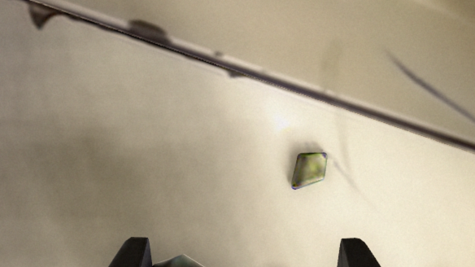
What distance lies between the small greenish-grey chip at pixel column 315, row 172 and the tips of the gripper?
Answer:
42 mm
